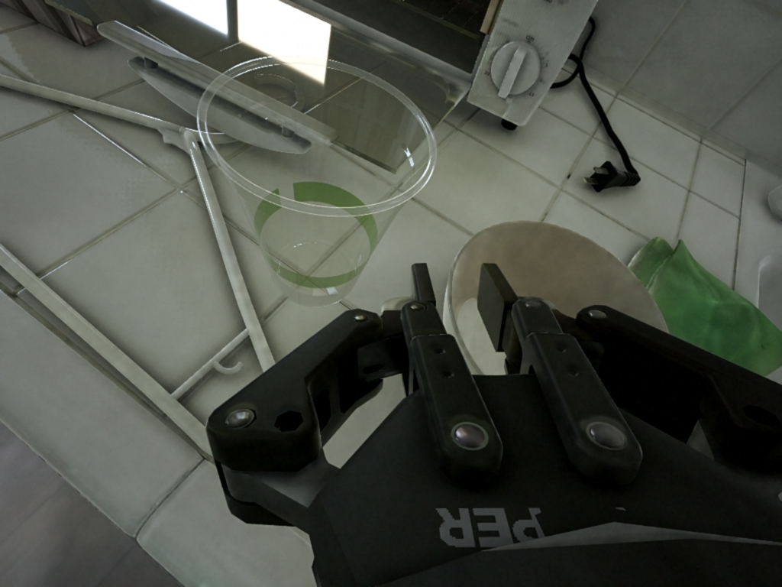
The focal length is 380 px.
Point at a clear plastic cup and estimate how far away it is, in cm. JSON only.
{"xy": [297, 141], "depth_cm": 20.6}
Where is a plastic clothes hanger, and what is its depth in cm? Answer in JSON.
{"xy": [14, 266], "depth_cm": 20.7}
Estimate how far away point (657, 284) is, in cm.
28.1
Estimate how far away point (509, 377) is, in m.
0.10
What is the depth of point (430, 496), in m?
0.07
